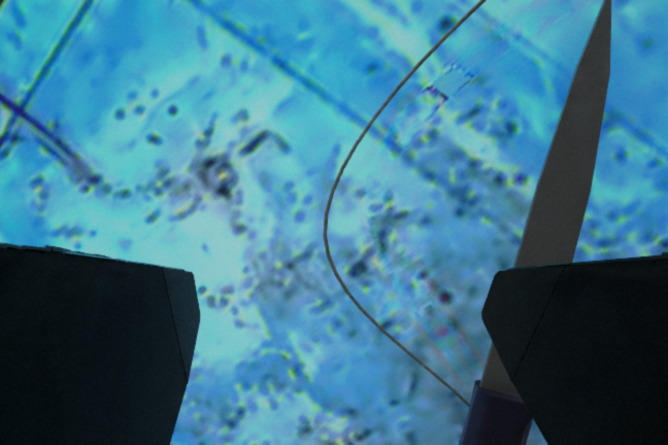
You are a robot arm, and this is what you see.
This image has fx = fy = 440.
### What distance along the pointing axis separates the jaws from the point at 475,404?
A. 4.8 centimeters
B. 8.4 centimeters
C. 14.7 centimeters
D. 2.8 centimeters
D. 2.8 centimeters

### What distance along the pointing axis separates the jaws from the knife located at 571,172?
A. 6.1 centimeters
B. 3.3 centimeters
A. 6.1 centimeters

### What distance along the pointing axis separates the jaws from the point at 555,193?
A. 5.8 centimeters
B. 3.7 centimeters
A. 5.8 centimeters

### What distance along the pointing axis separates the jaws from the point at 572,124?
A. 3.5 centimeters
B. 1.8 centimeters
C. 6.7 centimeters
C. 6.7 centimeters

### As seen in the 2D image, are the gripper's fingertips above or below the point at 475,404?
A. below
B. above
B. above

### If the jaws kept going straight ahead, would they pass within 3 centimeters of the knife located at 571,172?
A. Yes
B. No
B. No

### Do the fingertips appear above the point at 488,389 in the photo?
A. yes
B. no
A. yes

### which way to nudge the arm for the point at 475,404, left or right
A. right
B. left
A. right

